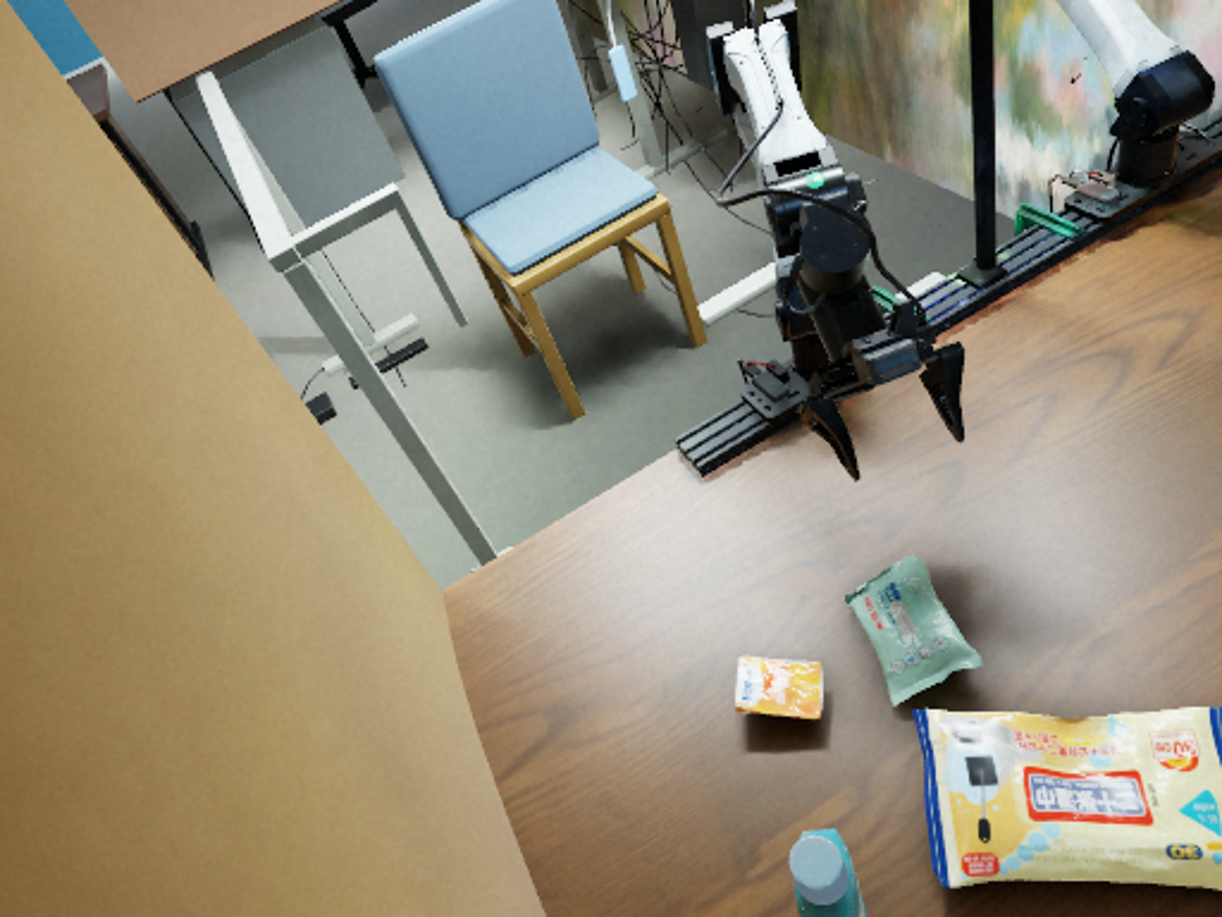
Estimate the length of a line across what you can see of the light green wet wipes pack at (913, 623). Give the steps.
Actual size ≈ 7.1 cm
Edges: (871, 644), (944, 610)
Size in pixels = √((944 - 871)² + (644 - 610)²) = 81 px
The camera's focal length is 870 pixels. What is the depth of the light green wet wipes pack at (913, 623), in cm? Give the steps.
Depth = focal length × actual size / size in pixels = 870 × 7.1 / 81 = 76.3 cm
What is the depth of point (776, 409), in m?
1.017
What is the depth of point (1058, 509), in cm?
85.4
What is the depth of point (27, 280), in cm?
41.4
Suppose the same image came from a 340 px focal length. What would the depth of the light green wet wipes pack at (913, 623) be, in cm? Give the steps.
Depth = focal length × actual size / size in pixels = 340 × 7.1 / 81 = 29.8 cm
